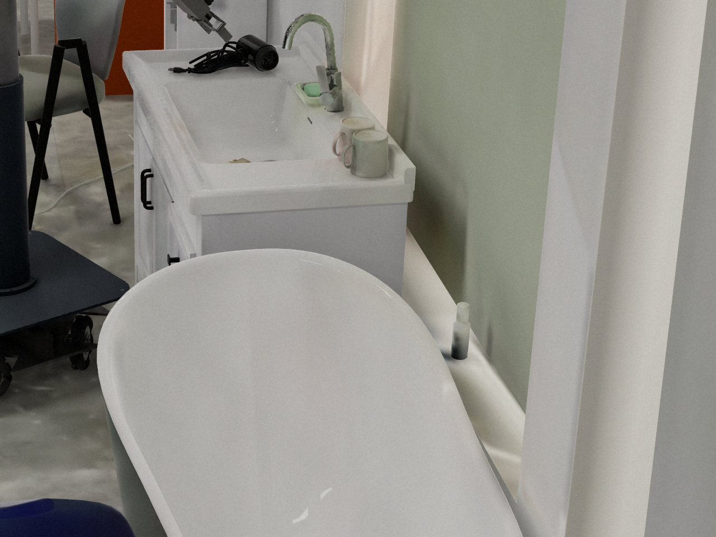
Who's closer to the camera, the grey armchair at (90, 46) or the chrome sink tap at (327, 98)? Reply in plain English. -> The nearer to the camera, of the grey armchair at (90, 46) and the chrome sink tap at (327, 98), is the chrome sink tap.
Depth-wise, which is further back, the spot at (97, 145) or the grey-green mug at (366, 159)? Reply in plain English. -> Of the spot at (97, 145) and the grey-green mug at (366, 159), the more distant from the viewpoint is the spot at (97, 145).
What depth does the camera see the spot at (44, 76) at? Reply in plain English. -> The camera is separated from the spot at (44, 76) by 540 centimeters.
